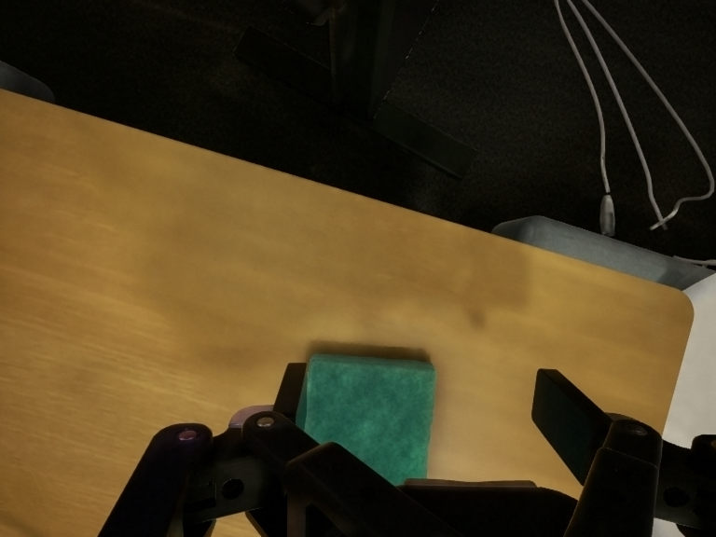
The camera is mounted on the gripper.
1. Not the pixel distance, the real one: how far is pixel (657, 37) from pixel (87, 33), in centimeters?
They're about 129.4cm apart.
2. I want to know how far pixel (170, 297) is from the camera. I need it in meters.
I'd say 0.210m.
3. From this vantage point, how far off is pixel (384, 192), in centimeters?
It's about 95.3cm away.
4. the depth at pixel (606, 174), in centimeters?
It's roughly 96.2cm from the lens.
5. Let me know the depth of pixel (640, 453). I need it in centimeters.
Approximately 10.1cm.
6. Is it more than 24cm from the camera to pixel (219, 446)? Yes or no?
no
